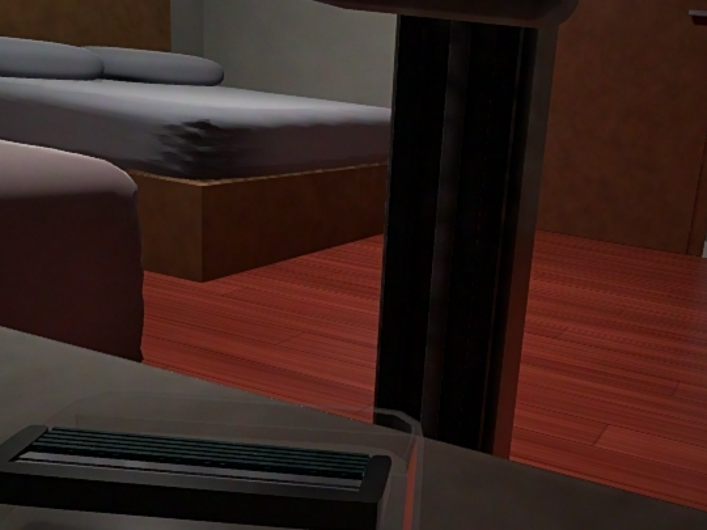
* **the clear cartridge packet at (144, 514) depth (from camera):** 8.5 centimetres
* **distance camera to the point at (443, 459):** 10.9 centimetres
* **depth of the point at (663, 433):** 157.8 centimetres
